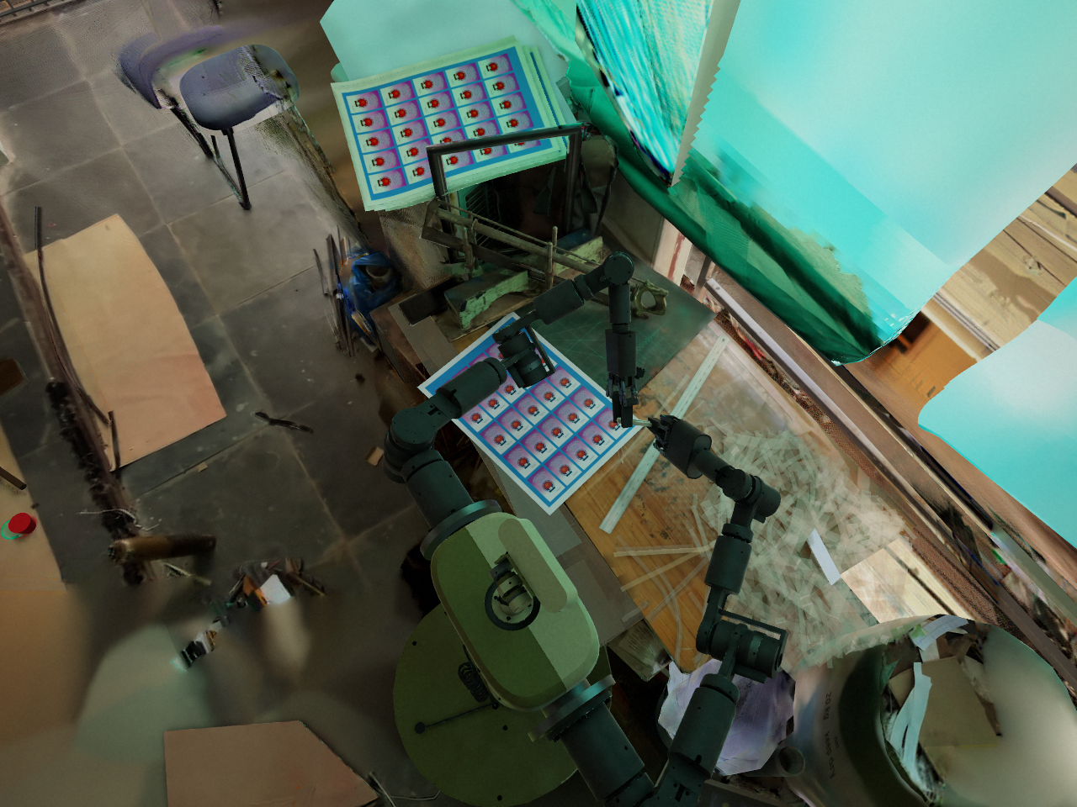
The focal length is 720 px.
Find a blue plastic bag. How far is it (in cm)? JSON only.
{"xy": [368, 271], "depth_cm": 264.3}
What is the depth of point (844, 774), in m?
1.651
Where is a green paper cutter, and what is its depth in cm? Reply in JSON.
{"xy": [558, 255], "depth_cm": 179.9}
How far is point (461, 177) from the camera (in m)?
1.706
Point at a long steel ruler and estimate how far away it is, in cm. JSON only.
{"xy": [652, 450], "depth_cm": 177.0}
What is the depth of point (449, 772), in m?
1.830
